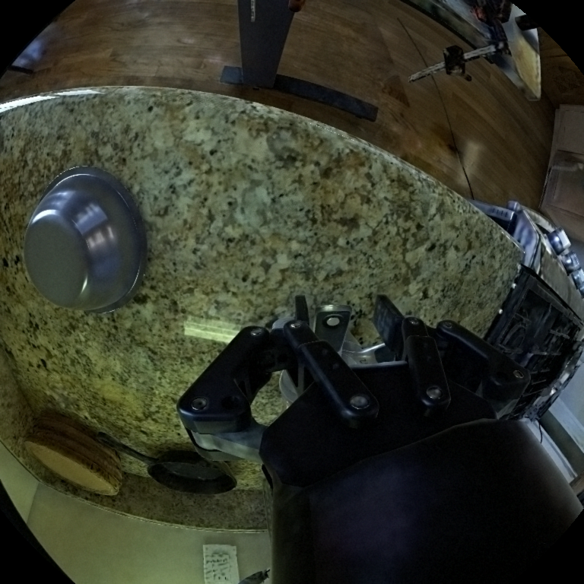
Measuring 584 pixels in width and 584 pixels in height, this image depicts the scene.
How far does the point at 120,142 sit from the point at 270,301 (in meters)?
0.191

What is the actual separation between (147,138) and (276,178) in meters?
0.109

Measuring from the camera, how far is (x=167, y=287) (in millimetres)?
202

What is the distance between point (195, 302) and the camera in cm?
21.3

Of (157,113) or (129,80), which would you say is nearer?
(157,113)

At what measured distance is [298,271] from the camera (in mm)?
216

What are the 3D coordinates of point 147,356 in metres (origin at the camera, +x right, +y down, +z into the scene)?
(-0.155, 0.069, 0.231)

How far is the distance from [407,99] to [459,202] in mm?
1155

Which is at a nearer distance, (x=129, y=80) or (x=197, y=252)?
(x=197, y=252)

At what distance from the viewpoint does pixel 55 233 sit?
117 millimetres

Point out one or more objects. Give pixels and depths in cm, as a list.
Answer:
- black frying pan [182, 474]: 35.8 cm
- stove grate [544, 367]: 43.6 cm
- silver metal bowl [77, 242]: 12.5 cm
- brown rounded block [80, 438]: 24.6 cm

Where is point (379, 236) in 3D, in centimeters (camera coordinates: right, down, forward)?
(7.9, -5.0, 21.3)

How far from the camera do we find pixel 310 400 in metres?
0.076

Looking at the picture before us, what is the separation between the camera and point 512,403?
68 millimetres

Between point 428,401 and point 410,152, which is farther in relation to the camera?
point 410,152

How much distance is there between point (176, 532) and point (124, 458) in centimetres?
19.0

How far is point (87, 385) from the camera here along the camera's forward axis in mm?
238

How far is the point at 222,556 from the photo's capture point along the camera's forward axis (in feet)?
0.908
